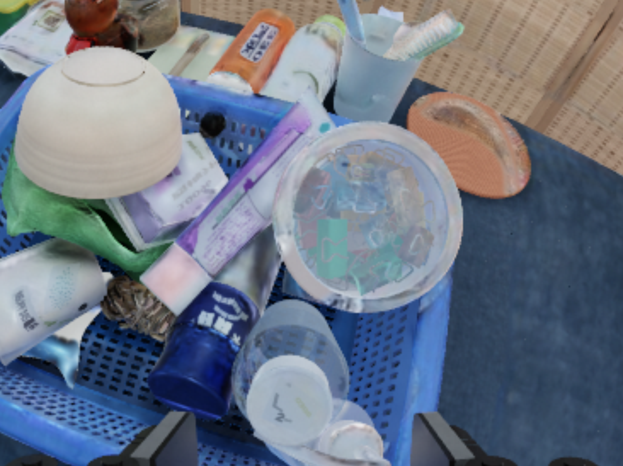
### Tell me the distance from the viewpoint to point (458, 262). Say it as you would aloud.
four hundred four millimetres

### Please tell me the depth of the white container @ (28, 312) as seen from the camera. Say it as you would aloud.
two hundred forty-six millimetres

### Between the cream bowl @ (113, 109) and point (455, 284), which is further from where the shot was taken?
point (455, 284)

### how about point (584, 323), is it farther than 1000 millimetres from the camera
no

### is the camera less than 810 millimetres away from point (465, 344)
yes

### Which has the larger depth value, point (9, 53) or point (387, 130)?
point (9, 53)

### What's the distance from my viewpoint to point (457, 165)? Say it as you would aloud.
four hundred sixty-one millimetres

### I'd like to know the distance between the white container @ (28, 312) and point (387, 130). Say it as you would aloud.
two hundred forty-four millimetres

